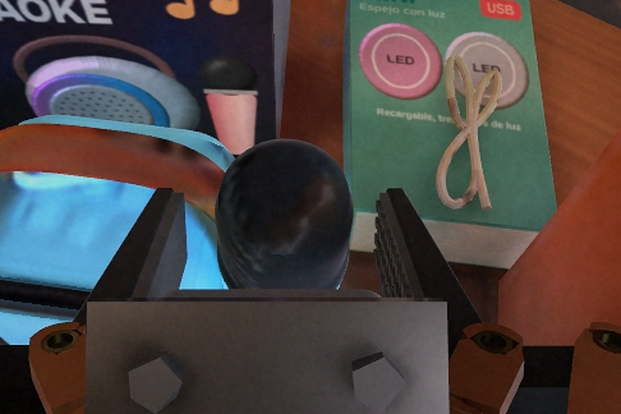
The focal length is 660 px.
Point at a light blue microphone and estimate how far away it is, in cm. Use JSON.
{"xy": [275, 210], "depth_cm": 16.0}
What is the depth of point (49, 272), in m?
0.20
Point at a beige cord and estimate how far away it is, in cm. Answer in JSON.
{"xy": [473, 119], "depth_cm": 27.4}
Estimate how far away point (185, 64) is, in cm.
25.0
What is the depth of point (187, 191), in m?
0.20
